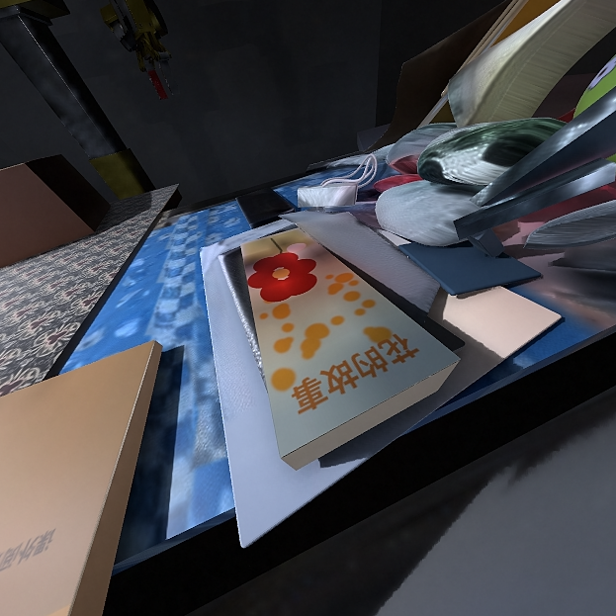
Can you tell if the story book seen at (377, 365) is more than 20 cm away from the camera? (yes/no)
No
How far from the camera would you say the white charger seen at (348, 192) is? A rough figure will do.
The camera is 26 cm from the white charger seen at (348, 192).
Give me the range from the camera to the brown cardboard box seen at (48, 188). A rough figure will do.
About 33 cm.
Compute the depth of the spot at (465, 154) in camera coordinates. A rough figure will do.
15 cm from the camera.
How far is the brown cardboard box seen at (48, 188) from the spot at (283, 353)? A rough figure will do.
~51 cm
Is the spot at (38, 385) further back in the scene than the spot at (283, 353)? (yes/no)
Yes
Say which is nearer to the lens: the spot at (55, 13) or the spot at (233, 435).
The spot at (233, 435), by the look of it.
